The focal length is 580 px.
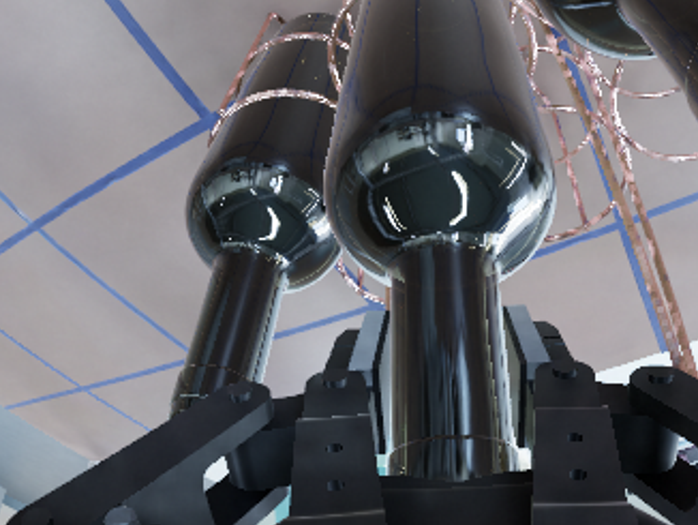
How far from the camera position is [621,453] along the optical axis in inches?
3.92

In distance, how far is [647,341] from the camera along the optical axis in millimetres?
576

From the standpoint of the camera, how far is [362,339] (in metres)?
0.134

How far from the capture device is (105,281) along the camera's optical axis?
0.557 meters

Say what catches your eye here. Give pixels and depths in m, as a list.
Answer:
- copper wire wine basket (675, 354): 0.126 m

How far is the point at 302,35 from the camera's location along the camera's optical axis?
28.1 centimetres

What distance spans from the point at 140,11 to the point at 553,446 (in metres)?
0.360

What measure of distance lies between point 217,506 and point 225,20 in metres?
0.310

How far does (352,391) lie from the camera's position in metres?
0.109

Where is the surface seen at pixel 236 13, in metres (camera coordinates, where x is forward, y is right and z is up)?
(0.334, -0.074, 0.152)

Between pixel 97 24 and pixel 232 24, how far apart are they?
0.321 ft

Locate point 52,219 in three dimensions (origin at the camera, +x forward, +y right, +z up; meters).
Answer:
(0.494, -0.278, 0.034)

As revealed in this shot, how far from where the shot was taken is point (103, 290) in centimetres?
56.9

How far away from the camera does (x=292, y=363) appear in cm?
64.0

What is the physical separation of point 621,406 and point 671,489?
20 mm
